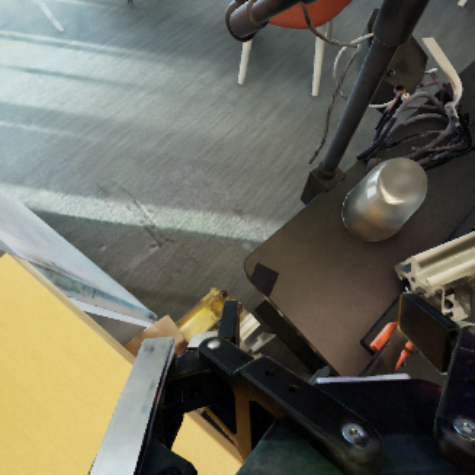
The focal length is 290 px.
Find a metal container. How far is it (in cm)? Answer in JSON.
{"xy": [390, 201], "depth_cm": 28.5}
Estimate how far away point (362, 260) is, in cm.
32.4
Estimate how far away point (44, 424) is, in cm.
28.0
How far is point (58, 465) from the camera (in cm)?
26.9
